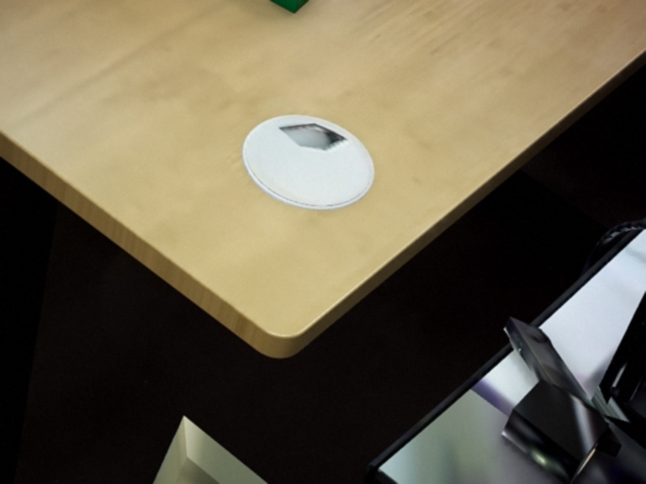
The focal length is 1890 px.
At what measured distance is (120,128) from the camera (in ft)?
4.277

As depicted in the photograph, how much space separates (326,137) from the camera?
134.2 centimetres

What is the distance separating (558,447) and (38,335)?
3.867ft

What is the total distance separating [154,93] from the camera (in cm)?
133.5

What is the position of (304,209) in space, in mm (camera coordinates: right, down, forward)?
(-13, -22, 1286)

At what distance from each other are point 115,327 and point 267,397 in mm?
197

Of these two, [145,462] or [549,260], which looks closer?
[145,462]

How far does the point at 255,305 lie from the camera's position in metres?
1.215

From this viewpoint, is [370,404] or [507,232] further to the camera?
[507,232]

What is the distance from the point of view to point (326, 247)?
49.82 inches

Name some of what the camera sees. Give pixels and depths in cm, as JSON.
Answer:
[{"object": "grommet cap", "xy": [291, 168], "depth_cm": 130.8}]

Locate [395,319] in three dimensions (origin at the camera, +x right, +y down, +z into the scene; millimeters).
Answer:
(89, 95, 2317)

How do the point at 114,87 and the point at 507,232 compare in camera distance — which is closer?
the point at 114,87

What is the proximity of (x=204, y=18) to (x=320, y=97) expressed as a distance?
0.362ft

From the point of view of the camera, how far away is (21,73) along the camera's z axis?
1321 millimetres

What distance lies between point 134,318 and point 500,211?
53.0cm

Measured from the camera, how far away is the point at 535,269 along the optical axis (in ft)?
7.975

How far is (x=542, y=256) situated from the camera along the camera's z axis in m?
2.450
